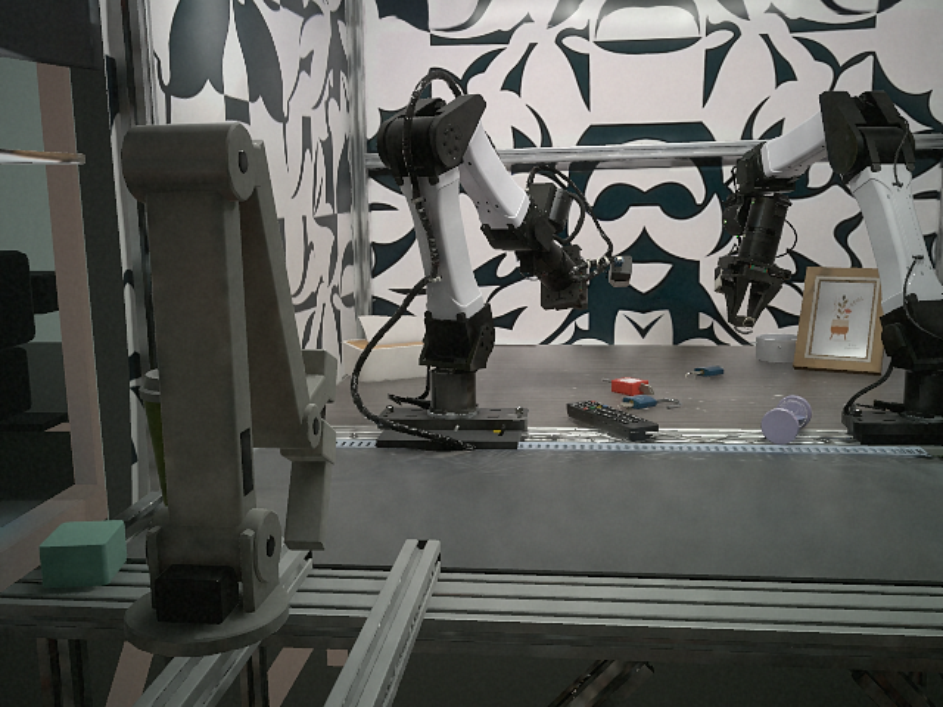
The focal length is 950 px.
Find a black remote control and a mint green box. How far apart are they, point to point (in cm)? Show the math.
Black remote control: pixel (625, 427), depth ≈ 122.2 cm
Mint green box: pixel (106, 550), depth ≈ 80.6 cm
Difference in the image plane ≈ 51.3 cm
Depth difference = 122.2 − 80.6 = 41.6 cm
Distance = √(difference in the image plane² + depth difference²) = √(51.3² + 41.6²) = 66.0 cm
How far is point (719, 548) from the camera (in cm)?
85.6
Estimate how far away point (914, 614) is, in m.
0.729
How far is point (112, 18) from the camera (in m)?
0.981
